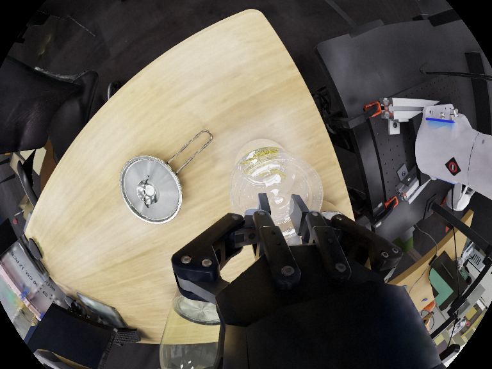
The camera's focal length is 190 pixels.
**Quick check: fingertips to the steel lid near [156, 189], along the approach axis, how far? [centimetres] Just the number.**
10.2

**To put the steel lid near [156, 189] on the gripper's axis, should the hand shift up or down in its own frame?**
down

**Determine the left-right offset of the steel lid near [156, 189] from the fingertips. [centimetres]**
17.3 to the left

